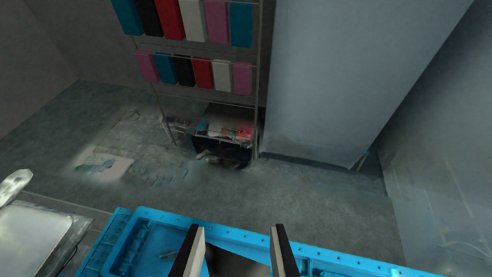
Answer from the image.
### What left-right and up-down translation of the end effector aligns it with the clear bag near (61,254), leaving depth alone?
14.4 centimetres left, then 4.7 centimetres down.

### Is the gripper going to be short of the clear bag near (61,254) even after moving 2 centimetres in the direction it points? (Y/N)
Y.

